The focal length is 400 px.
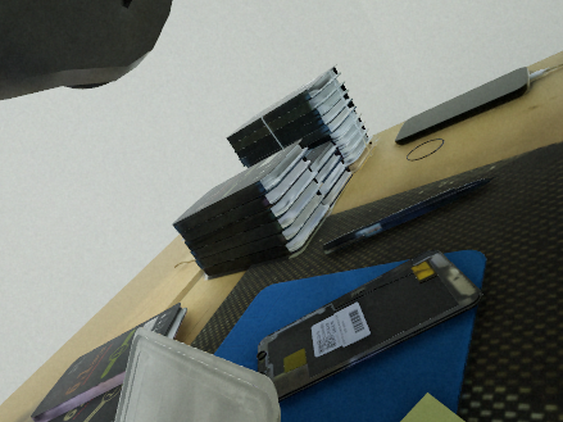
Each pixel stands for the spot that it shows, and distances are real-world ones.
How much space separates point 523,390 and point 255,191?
10.70 inches

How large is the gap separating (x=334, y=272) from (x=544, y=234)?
5.91 inches

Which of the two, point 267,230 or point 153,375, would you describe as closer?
point 153,375

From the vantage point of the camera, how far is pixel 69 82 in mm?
181

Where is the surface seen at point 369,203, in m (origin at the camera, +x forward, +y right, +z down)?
(0.427, 0.090, -0.006)

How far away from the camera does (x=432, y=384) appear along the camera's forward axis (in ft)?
0.62

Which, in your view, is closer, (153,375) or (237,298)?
(153,375)

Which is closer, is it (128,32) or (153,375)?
(128,32)

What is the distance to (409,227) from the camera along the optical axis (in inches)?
13.31

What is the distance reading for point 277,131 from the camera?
0.56 m

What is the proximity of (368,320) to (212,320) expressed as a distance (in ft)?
0.63

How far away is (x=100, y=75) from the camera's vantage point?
0.633ft

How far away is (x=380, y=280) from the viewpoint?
280 millimetres

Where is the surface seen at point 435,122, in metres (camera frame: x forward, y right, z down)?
(0.505, 0.182, -0.104)

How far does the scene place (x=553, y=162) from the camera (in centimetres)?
30.7

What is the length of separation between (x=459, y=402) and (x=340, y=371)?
66 millimetres

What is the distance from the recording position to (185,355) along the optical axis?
20.9 centimetres

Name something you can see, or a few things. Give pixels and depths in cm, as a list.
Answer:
- black phone screen assembly [422,291]: 24.7 cm
- small white barcode label [355,330]: 24.6 cm
